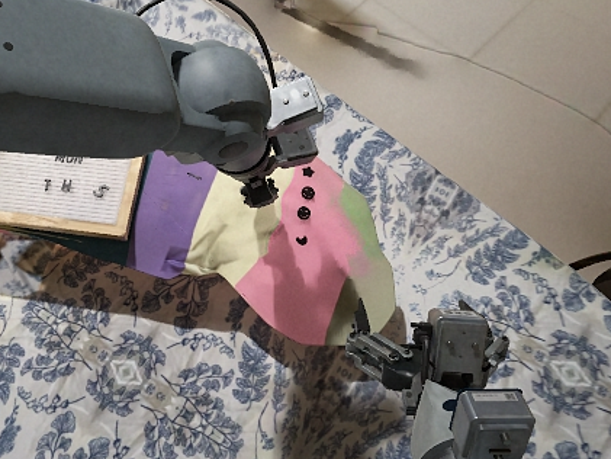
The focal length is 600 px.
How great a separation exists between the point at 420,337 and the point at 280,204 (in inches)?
13.94

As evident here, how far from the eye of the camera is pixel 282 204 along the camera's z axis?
0.813m

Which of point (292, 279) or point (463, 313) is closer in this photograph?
point (463, 313)

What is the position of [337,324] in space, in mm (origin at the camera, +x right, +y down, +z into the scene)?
(39, 125, 809)

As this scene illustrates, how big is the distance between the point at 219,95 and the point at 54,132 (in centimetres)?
14.0

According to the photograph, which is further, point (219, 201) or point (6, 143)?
point (219, 201)

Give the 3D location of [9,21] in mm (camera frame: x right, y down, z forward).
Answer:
(-177, -125, 331)

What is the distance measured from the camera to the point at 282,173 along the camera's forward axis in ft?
2.705

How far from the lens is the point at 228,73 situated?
18.28 inches

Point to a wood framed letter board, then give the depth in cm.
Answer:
(15, 198), 77.3 cm

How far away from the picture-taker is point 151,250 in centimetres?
79.2

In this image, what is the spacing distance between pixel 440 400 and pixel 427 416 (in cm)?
1.6

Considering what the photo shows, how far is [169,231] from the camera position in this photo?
792mm

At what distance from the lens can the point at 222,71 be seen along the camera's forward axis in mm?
463

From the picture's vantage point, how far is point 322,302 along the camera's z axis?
80.9 centimetres

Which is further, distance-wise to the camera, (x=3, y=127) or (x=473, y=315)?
(x=473, y=315)

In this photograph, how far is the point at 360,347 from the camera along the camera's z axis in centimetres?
57.3

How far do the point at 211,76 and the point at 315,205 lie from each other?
38.4 centimetres
